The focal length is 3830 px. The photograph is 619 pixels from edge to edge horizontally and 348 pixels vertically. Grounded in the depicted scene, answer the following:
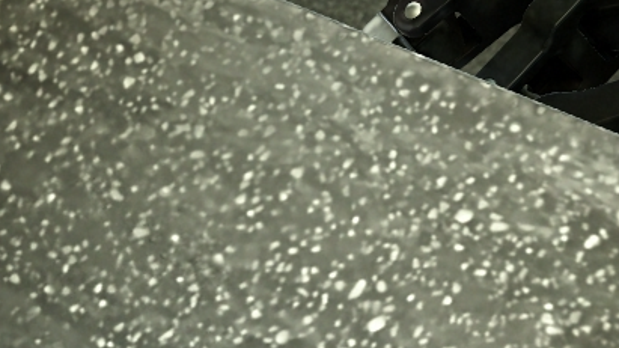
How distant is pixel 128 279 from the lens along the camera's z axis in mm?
896

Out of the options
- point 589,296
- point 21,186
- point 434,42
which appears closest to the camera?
point 589,296

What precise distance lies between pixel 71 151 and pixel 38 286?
3.5 cm

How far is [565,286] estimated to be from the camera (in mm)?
862

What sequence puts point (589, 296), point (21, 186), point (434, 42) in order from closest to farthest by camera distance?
point (589, 296)
point (21, 186)
point (434, 42)

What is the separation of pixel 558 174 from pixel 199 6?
10.4 cm

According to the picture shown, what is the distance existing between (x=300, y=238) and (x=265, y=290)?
0.57 inches

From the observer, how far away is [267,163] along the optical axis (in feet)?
2.949

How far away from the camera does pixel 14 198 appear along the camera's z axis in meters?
0.915

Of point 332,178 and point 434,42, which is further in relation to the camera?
point 434,42

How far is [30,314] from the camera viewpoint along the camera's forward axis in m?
0.900

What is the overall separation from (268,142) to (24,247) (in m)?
0.063

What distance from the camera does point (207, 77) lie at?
91.4cm

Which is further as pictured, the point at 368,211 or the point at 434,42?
the point at 434,42

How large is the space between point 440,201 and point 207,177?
0.058 m

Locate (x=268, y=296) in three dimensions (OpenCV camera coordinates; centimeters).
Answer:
(-0.9, 2.8, 88.4)

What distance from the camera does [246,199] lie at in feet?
2.940

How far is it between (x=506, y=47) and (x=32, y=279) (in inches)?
6.02

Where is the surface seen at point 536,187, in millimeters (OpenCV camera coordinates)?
(52, 3, 875)

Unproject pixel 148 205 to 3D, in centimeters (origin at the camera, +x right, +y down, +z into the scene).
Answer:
(-3.8, 0.7, 90.3)

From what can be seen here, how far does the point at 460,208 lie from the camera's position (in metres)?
0.879

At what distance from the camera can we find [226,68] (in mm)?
913

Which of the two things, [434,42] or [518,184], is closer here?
[518,184]
